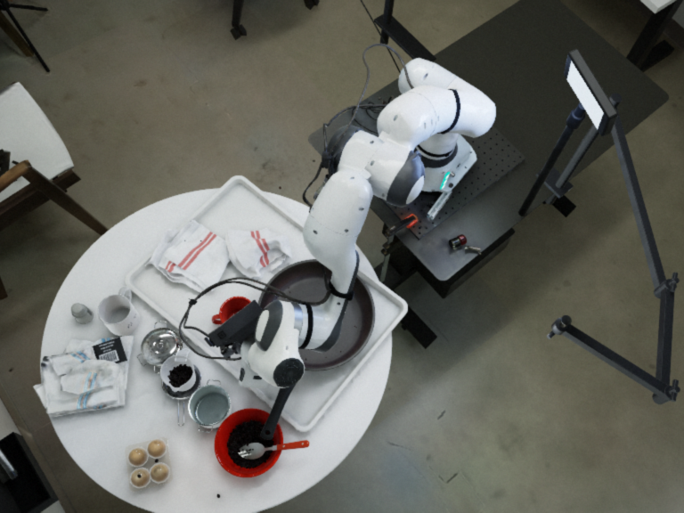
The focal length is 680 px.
Along whichever side is longest, how long is the white mug at pixel <115, 307> (metres)? Round it. Just the number.
0.1
Confirm or deny: the white mug at pixel <115, 307> is wider than 0.19 meters. (Y/N)
N
